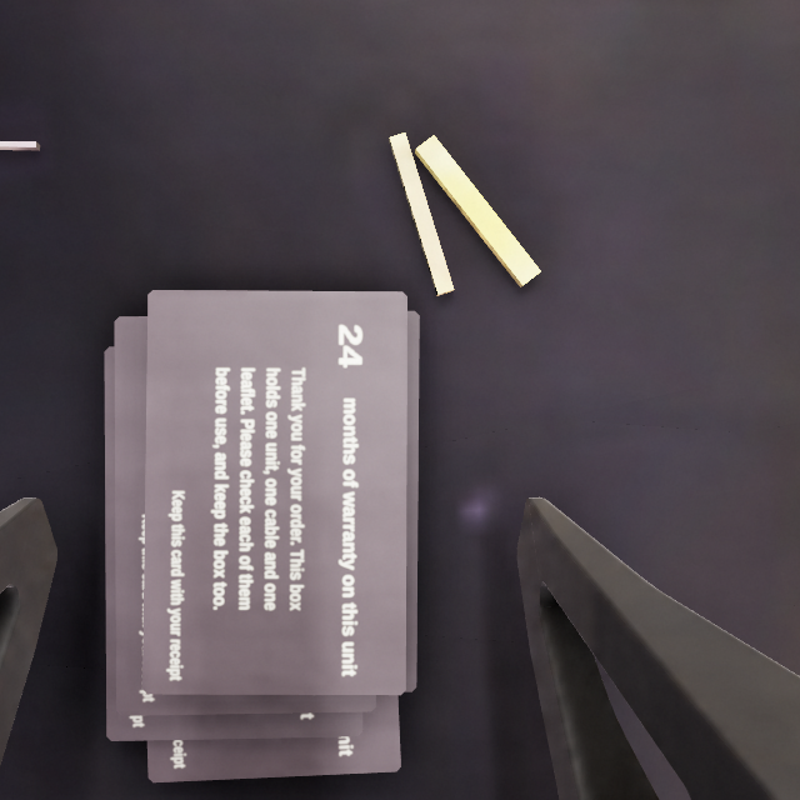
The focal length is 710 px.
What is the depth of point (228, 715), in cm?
14.7
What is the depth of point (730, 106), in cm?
16.1
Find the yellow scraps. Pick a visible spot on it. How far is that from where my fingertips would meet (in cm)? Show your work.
Where the fingertips would meet: at (285, 524), depth ≈ 12.5 cm
Yellow scraps: at (430, 153), depth ≈ 15.7 cm
Forward = object depth − fingertip depth = 15.7 − 12.5 = 3.2 cm
Right of the fingertips ≈ 2.9 cm
Down from the fingertips ≈ -7.6 cm
Straight-line distance = √(forward² + right² + down²) = √(3.2² + 2.9² + (-7.6)²) = 8.7 cm
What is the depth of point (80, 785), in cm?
15.5
